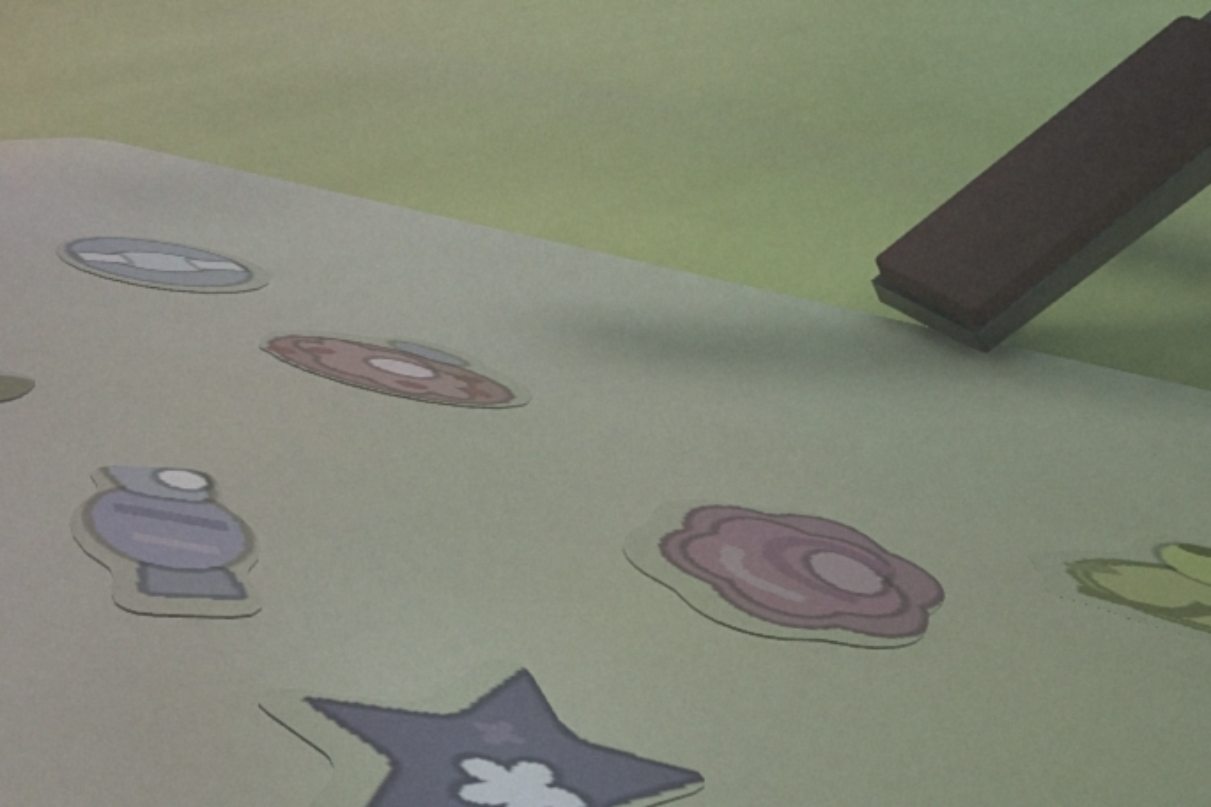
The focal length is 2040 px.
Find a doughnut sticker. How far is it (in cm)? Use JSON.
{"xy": [468, 384], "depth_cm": 19.9}
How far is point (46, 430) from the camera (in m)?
0.172
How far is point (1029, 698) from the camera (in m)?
0.146
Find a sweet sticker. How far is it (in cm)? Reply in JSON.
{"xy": [174, 524], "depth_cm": 15.5}
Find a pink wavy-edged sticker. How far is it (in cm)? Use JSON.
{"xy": [739, 560], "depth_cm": 16.3}
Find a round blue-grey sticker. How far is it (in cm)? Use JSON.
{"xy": [158, 261], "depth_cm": 23.1}
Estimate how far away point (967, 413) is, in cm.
21.6
